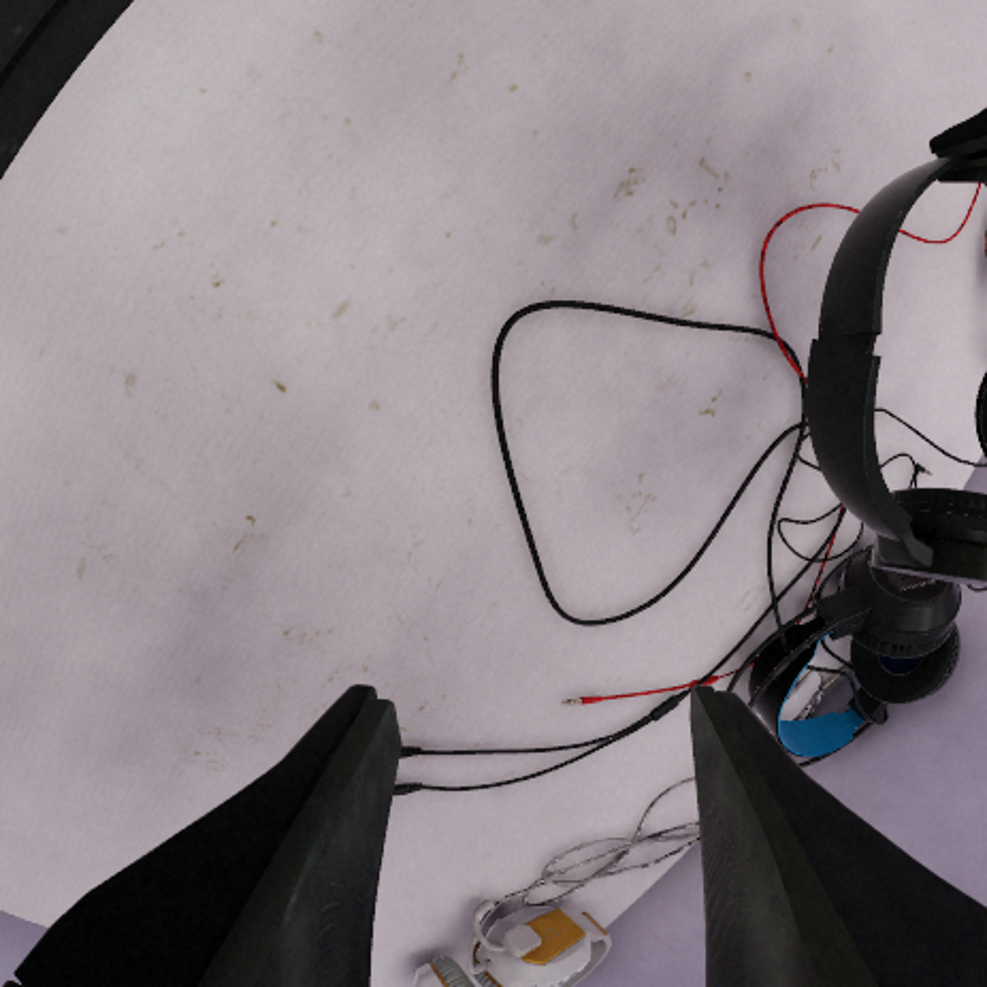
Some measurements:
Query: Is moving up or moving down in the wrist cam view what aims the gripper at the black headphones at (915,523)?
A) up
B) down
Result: A) up
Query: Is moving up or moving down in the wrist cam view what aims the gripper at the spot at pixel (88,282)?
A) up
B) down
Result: A) up
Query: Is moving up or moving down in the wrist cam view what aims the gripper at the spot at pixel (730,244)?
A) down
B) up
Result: B) up
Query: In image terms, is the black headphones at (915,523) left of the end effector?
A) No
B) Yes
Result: A) No
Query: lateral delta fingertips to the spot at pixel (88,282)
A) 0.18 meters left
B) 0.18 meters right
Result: A) 0.18 meters left
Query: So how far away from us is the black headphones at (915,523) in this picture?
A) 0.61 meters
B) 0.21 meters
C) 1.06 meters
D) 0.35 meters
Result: B) 0.21 meters
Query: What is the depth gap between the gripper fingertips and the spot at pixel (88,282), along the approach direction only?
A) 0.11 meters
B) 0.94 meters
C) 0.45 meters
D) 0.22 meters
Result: A) 0.11 meters
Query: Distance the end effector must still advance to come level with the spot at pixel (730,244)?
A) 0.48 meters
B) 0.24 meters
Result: B) 0.24 meters
